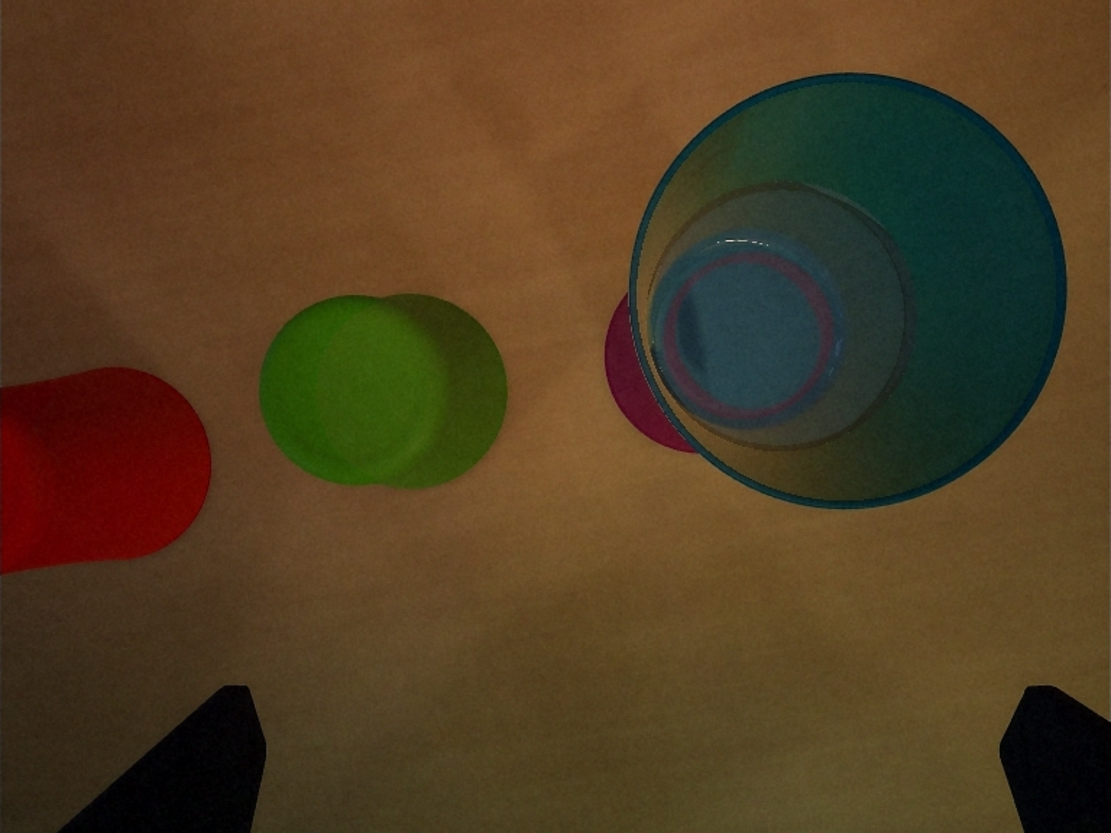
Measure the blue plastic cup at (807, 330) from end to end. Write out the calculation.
Real size ≈ 7.9 cm
Edge pixels: (692, 446), (1003, 135)
Size in the image = √((1003 − 692)² + (446 − 135)²) = 440 px
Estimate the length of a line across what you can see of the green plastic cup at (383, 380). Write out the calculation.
Real size ≈ 5.4 cm
Edge pixels: (383, 297), (383, 484)
Size in the image = 484 − 297 = 187 px
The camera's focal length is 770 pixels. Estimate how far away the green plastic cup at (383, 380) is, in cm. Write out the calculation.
Distance from the camera = focal length × real size ÷ size in the image = 770 × 5.4 ÷ 187 = 22.2 cm
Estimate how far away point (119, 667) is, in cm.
31.1
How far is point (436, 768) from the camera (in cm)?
31.0
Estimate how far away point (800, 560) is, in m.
0.304
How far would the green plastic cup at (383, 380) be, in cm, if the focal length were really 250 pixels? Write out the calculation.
Distance from the camera = focal length × real size ÷ size in the image = 250 × 5.4 ÷ 187 = 7.2 cm
